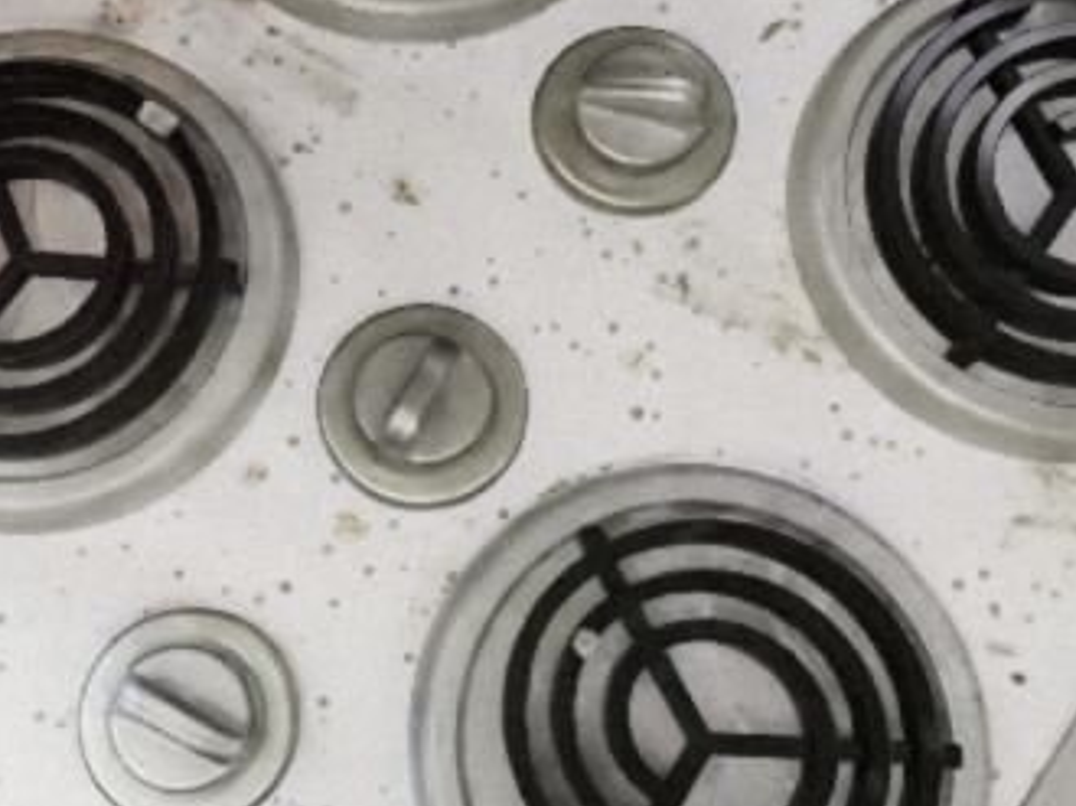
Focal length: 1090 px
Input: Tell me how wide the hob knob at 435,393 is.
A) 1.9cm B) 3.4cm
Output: B
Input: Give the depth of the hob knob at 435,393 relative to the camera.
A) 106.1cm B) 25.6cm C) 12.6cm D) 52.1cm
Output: B
